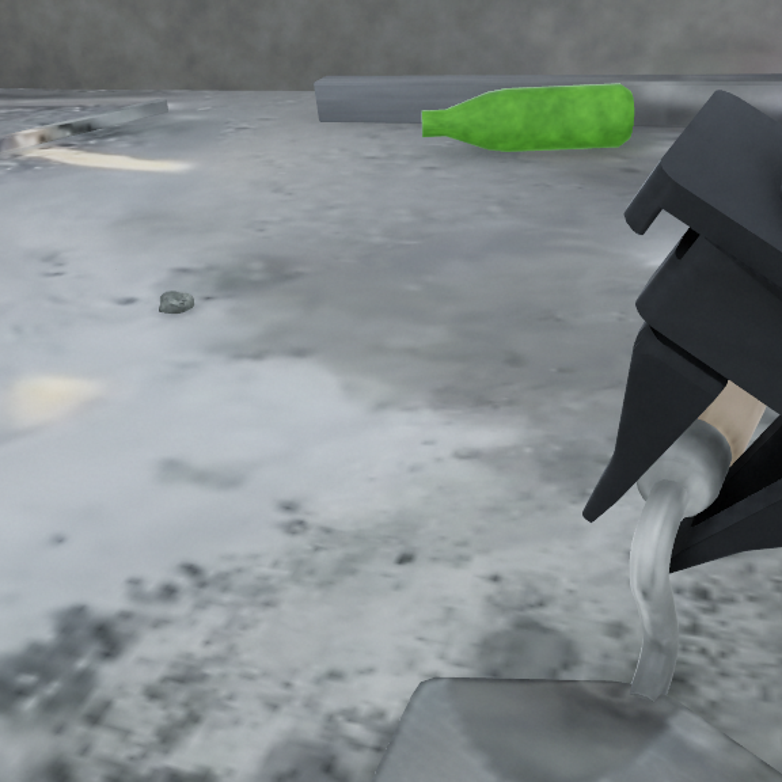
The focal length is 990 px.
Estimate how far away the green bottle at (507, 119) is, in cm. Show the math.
Actual size: about 21.9 cm
Edges: (422, 123), (633, 114)
Size in the image = sqrt((633 - 422)^2 + (123 - 114)^2) = 211 px
Depth = focal length * actual size / size in the image = 990 * 21.9 / 211 = 102.8 cm
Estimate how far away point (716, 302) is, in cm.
19.4
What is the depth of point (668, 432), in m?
0.220
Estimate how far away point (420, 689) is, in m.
0.278
